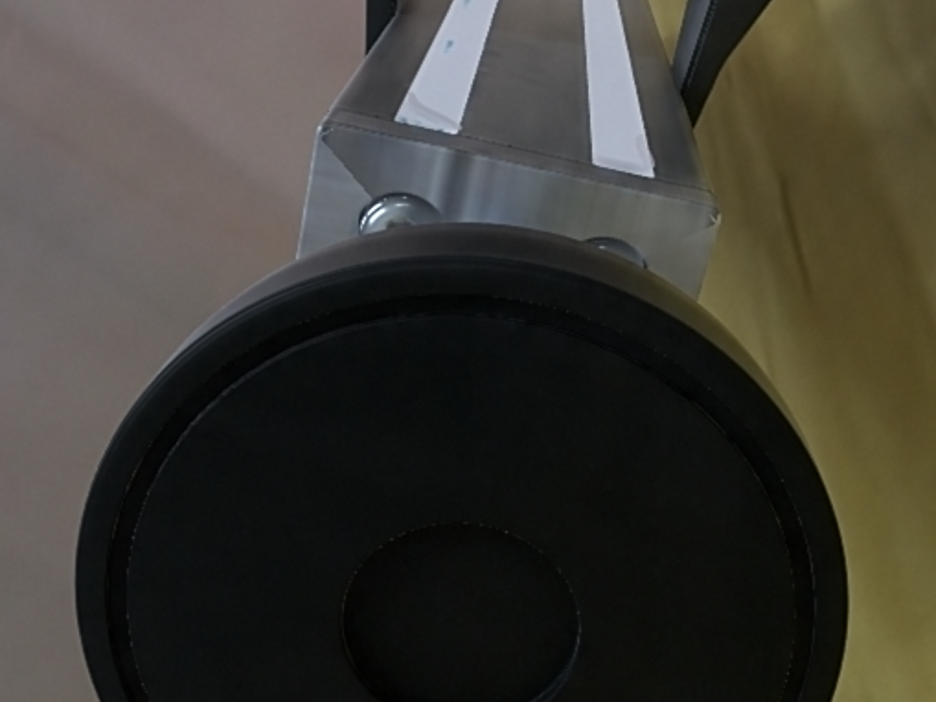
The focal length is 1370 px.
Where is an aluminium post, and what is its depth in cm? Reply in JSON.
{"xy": [368, 537], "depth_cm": 10.0}
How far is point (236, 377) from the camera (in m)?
0.097
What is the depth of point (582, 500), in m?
0.099
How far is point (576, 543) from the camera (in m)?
0.100
